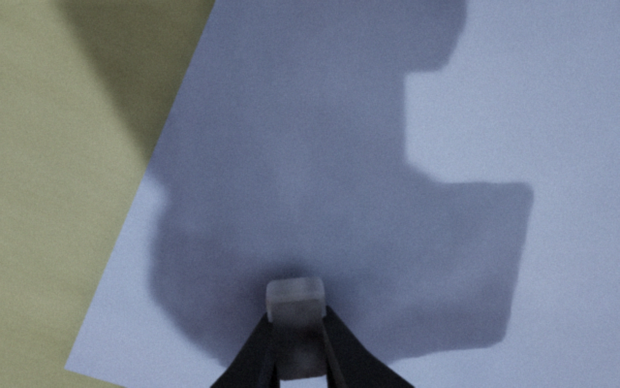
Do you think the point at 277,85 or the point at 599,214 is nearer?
the point at 277,85

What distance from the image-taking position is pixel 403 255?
4.49 inches

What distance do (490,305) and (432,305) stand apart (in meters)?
0.023

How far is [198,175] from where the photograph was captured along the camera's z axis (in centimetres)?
9.9

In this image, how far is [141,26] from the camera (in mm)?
86

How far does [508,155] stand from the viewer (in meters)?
0.103

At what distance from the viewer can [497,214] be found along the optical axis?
11.0 centimetres

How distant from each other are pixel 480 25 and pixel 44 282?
158 millimetres

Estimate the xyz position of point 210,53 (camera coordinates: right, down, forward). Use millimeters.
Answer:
(-26, -37, 87)

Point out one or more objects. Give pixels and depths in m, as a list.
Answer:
- small eraser (304,323): 0.095 m

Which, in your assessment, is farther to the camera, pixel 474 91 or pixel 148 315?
pixel 148 315

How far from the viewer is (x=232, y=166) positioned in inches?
3.89

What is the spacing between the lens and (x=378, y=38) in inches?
3.47

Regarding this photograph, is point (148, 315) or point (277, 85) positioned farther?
point (148, 315)

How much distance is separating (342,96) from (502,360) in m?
0.126

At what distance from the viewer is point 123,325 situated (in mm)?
118

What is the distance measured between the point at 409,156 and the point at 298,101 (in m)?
0.037

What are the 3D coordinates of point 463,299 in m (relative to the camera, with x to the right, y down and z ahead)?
(0.057, 0.039, 0.123)
